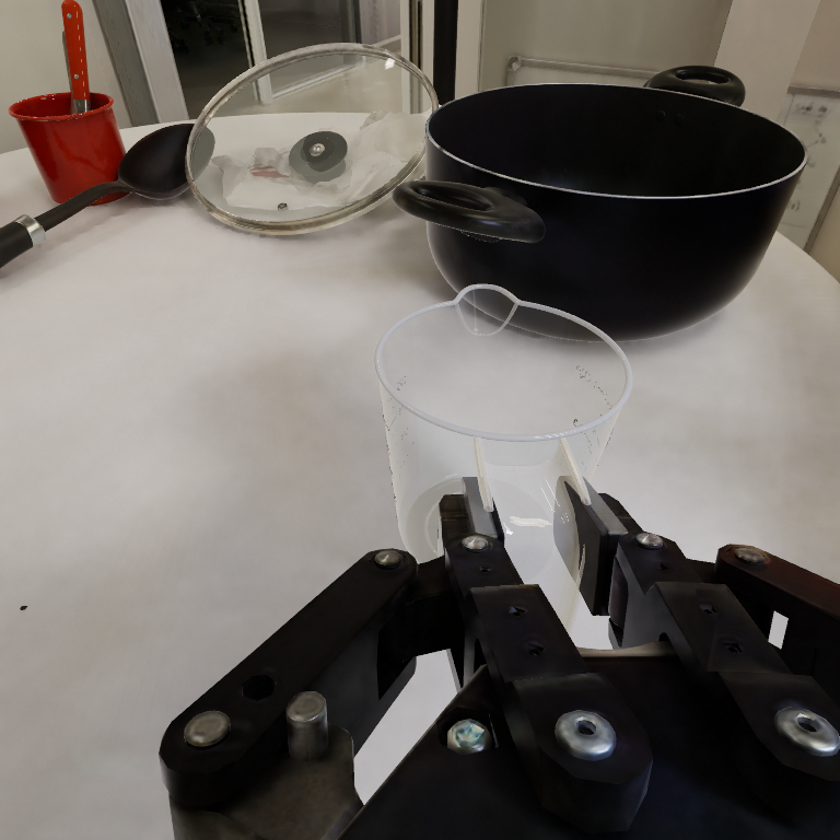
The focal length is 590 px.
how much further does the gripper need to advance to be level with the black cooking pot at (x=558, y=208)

7.4 inches

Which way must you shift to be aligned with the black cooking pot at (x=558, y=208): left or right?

Right

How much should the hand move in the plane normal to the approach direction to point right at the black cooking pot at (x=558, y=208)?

Right by 2.1 inches, then up by 3.5 inches

